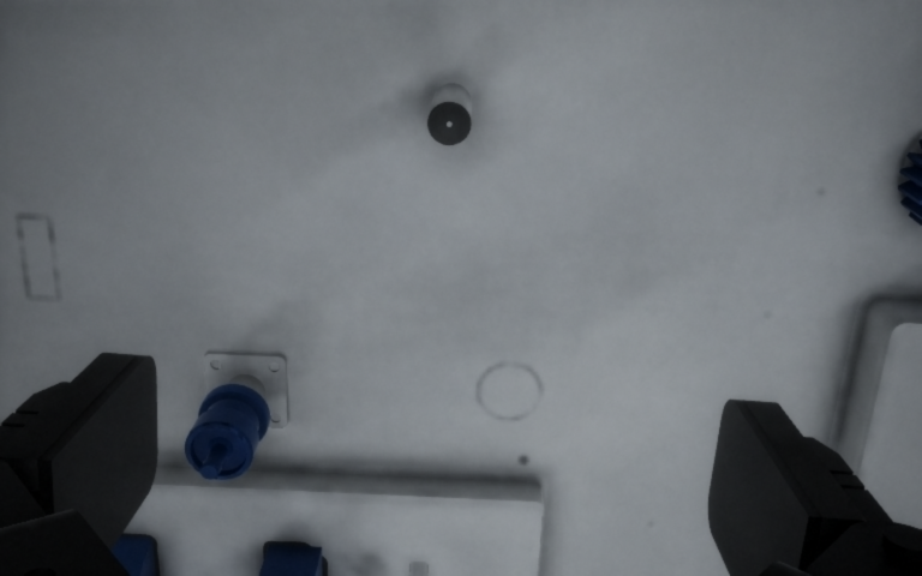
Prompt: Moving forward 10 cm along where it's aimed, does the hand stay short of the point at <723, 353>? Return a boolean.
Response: false

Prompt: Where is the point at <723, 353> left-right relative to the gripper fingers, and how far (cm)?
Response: 6 to the right

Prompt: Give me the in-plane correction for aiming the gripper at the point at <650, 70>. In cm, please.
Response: 4 to the right, 5 up

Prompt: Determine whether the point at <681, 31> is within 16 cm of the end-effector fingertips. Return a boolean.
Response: true

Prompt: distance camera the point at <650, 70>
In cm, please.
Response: 18

